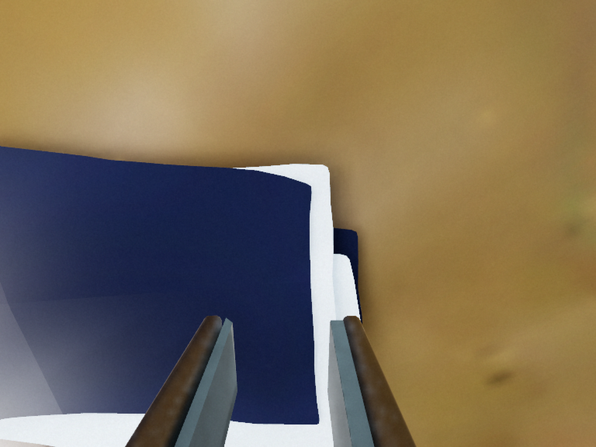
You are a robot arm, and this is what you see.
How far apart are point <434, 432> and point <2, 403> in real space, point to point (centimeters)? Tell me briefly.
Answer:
Point <434, 432> and point <2, 403> are 22.8 centimeters apart.
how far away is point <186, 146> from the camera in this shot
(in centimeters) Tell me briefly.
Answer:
Seen from the camera, point <186, 146> lies at a depth of 11.8 centimeters.
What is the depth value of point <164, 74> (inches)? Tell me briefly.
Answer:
Point <164, 74> sits 4.4 inches from the camera.
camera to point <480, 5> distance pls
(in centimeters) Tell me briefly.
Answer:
Measured from the camera, point <480, 5> is 9.0 centimeters away.
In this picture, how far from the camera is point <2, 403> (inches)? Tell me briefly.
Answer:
The range from the camera to point <2, 403> is 6.5 inches.
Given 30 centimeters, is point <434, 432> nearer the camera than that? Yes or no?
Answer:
Yes.
